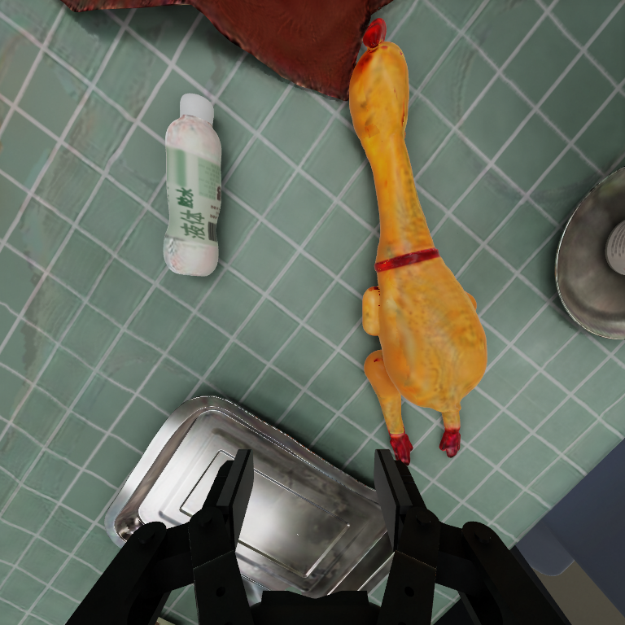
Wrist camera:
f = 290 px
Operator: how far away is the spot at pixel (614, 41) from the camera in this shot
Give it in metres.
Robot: Roughly 0.209m
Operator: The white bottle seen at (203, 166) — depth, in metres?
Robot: Roughly 0.193m
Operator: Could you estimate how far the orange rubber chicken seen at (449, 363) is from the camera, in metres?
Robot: Roughly 0.181m
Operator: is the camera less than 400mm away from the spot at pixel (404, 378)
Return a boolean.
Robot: True
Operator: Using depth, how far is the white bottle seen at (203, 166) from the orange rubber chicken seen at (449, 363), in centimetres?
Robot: Roughly 20.6cm
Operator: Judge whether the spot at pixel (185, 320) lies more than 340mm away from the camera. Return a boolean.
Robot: False
